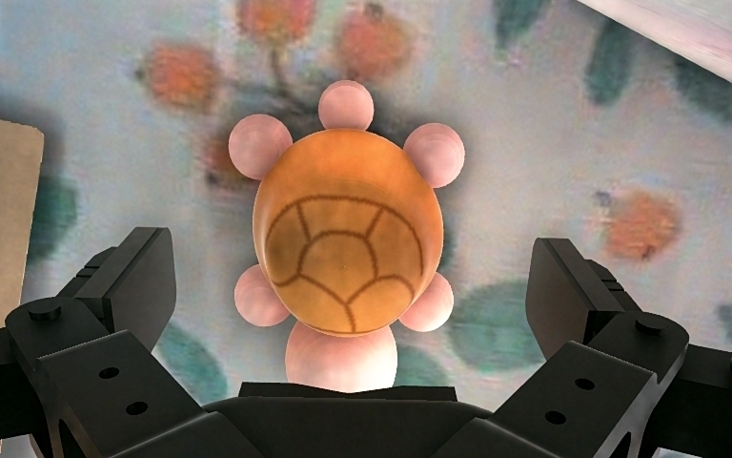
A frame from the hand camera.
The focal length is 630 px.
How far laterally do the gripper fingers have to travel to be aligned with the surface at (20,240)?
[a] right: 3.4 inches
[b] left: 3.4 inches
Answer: b
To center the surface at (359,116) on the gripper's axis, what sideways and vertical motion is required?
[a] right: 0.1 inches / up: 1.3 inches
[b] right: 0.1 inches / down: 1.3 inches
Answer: a
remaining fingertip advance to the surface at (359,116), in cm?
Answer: 0.7 centimeters
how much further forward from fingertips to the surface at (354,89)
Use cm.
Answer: 0.8 centimeters
